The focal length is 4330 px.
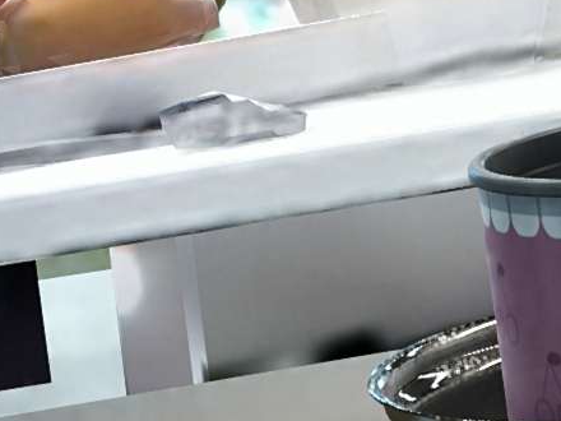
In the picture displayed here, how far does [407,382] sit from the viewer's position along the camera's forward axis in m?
0.61

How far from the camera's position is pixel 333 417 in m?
0.73

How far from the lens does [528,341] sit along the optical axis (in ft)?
1.89

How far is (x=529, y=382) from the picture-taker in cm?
57.9

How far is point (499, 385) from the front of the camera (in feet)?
2.05

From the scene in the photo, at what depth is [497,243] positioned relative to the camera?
580 mm
